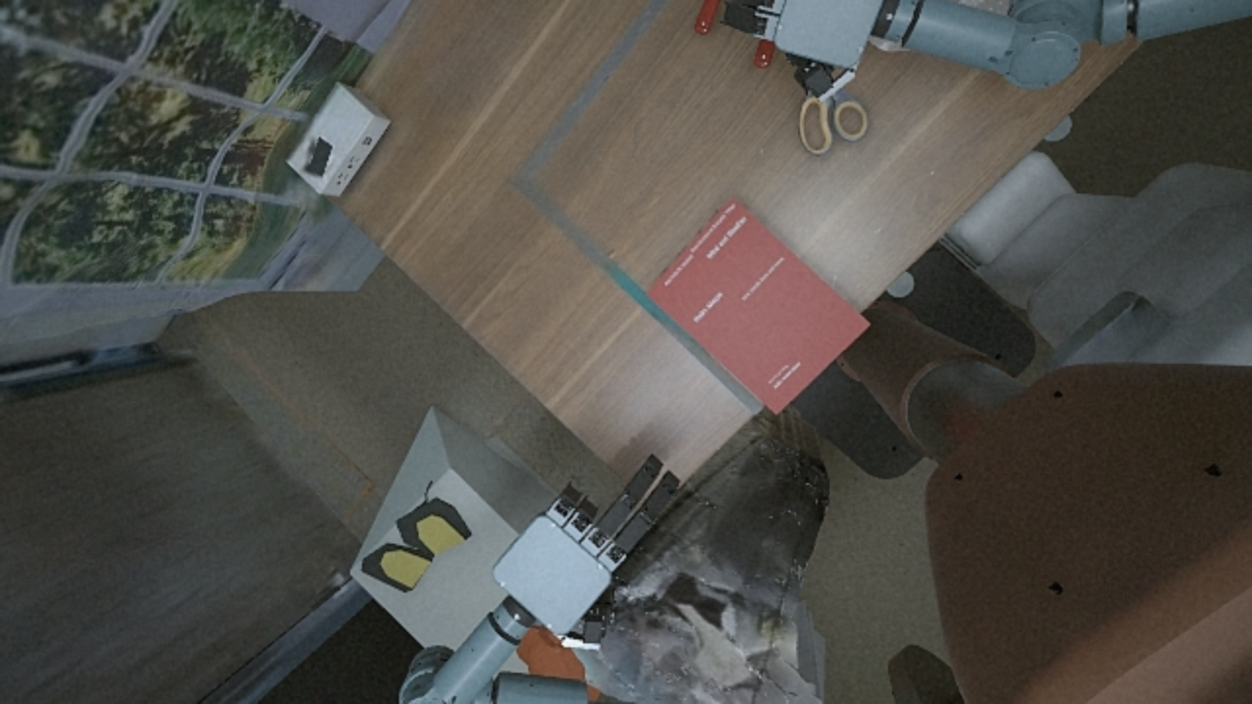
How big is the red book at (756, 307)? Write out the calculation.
Real span ~ 23.7 cm
Endpoints: (688, 245), (823, 369)
Span in the image = sqrt((823 - 688)**2 + (369 - 245)**2) = 183 px
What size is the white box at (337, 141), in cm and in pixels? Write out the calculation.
Real span ~ 14.8 cm
Endpoints: (309, 184), (367, 97)
Span in the image = sqrt((367 - 309)**2 + (184 - 97)**2) = 105 px
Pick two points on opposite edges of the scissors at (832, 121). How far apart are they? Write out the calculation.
Real span ~ 8.4 cm
Endpoints: (798, 126), (868, 117)
Span in the image = sqrt((868 - 798)**2 + (126 - 117)**2) = 71 px
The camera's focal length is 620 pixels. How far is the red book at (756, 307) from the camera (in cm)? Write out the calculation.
Distance = focal length * real span / span in the image = 620 * 23.7 / 183 = 80.3 cm
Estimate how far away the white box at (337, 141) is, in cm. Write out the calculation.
Distance = focal length * real span / span in the image = 620 * 14.8 / 105 = 87.4 cm
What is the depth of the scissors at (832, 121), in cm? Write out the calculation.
Distance = focal length * real span / span in the image = 620 * 8.4 / 71 = 73.4 cm
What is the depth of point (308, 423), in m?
2.027
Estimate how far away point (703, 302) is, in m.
0.817
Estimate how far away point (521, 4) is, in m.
0.830
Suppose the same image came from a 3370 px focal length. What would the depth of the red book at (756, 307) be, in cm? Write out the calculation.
Distance = focal length * real span / span in the image = 3370 * 23.7 / 183 = 436.4 cm
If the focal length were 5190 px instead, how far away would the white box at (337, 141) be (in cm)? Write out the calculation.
Distance = focal length * real span / span in the image = 5190 * 14.8 / 105 = 731.5 cm
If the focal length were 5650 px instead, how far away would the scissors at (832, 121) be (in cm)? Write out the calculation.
Distance = focal length * real span / span in the image = 5650 * 8.4 / 71 = 668.5 cm
